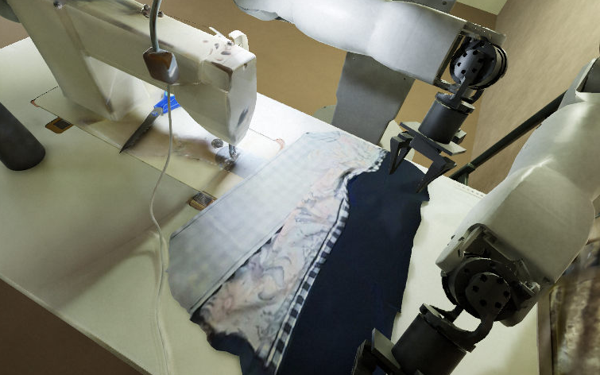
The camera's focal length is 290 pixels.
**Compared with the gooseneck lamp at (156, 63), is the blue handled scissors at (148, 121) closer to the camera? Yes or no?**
No

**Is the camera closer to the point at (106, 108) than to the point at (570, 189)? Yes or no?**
No

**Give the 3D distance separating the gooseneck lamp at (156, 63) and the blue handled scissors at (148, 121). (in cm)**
25.1

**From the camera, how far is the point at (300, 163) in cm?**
58.7

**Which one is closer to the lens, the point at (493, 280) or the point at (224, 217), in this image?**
point at (493, 280)

